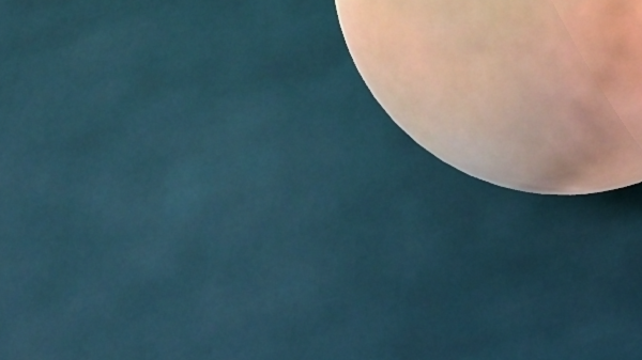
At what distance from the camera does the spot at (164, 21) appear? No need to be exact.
47 cm

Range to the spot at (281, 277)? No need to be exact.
41 cm

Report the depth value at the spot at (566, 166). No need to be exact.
36 cm

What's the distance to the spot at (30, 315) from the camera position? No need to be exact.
43 cm

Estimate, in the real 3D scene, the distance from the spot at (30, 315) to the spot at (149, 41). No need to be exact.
6 cm

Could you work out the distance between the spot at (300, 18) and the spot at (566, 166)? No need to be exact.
10 cm

